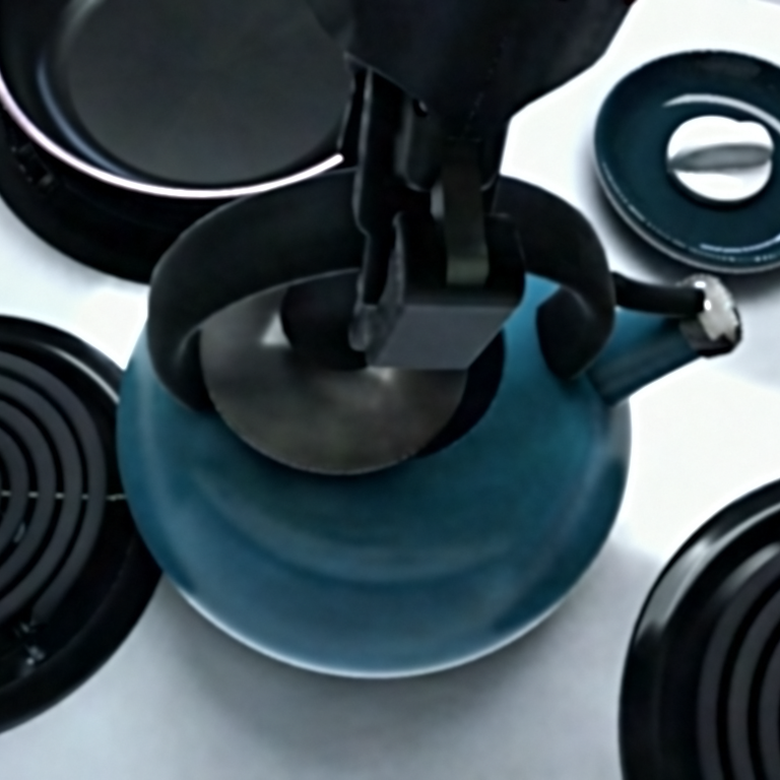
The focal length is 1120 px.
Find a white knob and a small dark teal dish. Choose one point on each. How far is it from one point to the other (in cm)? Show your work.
White knob: at (733, 172), depth: about 54.9 cm
Small dark teal dish: at (778, 93), depth: about 57.2 cm
Offset in the image plane: about 5.4 cm
Depth offset = 57.2 - 54.9 = 2.3 cm
Total distance = sqrt(offset in the image plane^2 + depth offset^2) = sqrt(5.4^2 + 2.3^2) = 5.9 cm
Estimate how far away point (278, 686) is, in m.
0.449
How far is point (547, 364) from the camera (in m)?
0.401
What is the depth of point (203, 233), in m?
0.335
